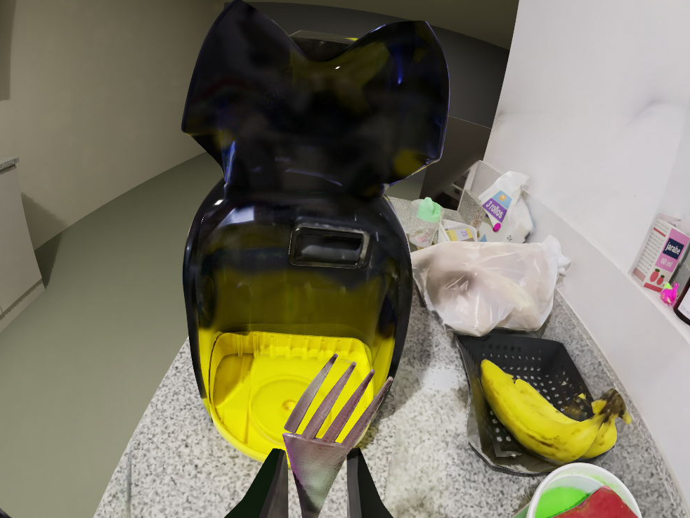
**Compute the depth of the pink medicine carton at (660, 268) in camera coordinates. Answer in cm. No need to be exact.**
Roughly 32 cm.

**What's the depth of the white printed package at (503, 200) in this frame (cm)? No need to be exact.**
Close to 68 cm.

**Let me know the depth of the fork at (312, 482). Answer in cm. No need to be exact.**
About 9 cm from the camera.

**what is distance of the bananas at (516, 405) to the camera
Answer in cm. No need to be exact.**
The camera is 33 cm from the bananas at (516, 405).

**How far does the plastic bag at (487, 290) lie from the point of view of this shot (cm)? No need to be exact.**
Somewhere near 44 cm.

